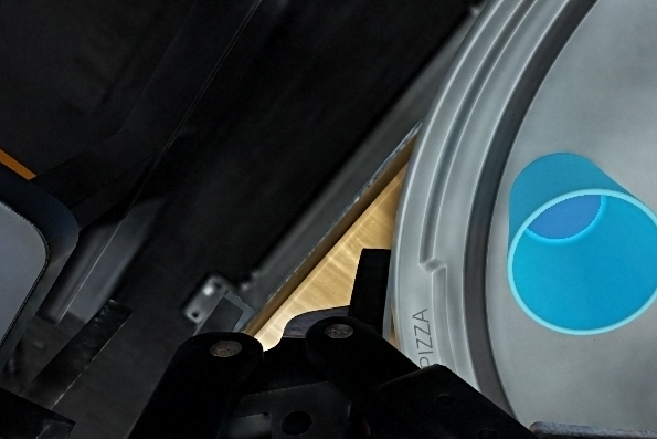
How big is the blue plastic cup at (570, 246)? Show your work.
Real span ≈ 5.3 cm
Edges: (509, 198), (648, 308)
Apparent span = √((648 − 509)² + (308 − 198)²) = 177 px
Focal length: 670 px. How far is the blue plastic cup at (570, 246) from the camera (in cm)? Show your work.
Distance from the camera = focal length × real span / apparent span = 670 × 5.3 / 177 = 20.1 cm
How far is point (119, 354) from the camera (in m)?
1.16
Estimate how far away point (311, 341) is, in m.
0.11
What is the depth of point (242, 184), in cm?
101.4
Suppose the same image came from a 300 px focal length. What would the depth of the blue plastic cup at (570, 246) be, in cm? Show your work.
Distance from the camera = focal length × real span / apparent span = 300 × 5.3 / 177 = 9.0 cm
